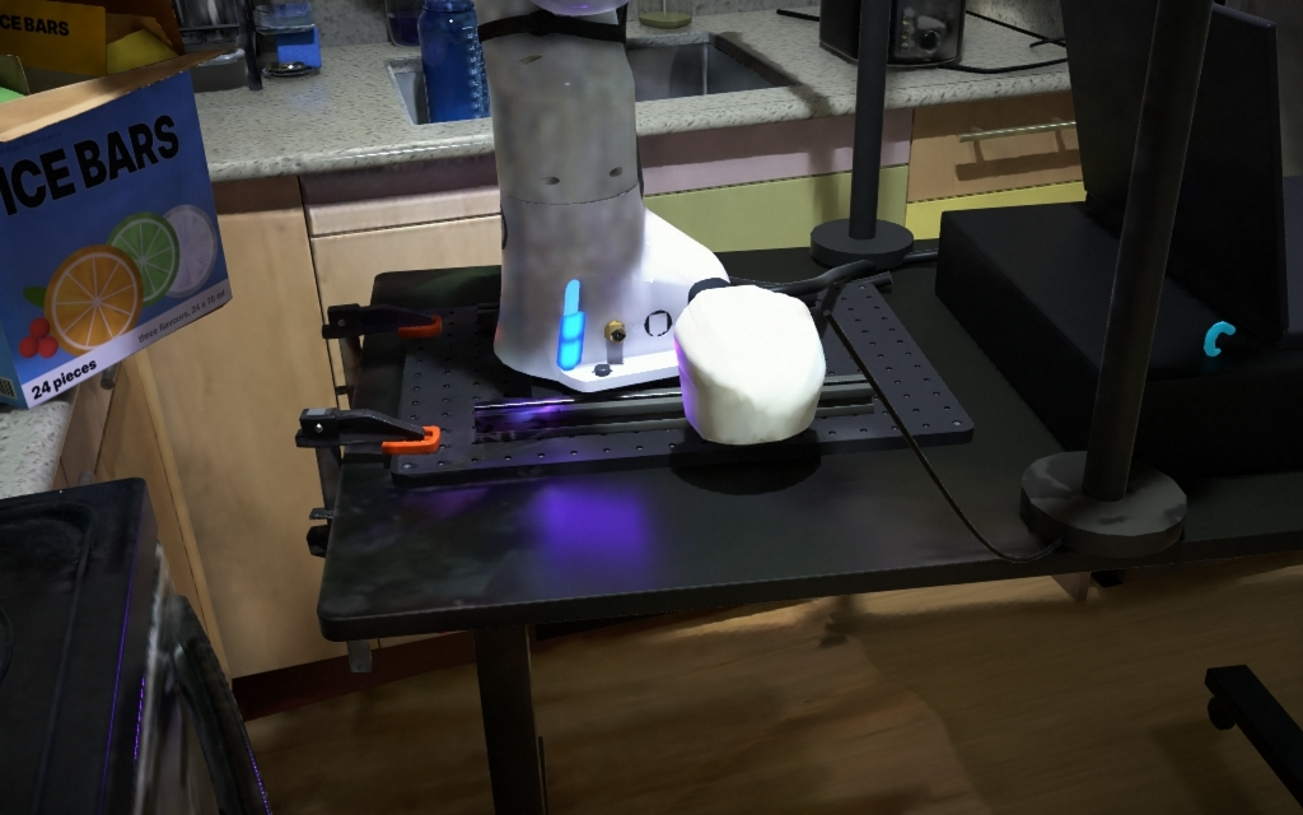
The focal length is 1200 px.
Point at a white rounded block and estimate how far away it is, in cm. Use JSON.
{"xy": [764, 394], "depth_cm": 84.8}
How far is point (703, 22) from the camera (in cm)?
201.5
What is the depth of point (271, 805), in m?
1.67
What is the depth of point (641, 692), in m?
1.85
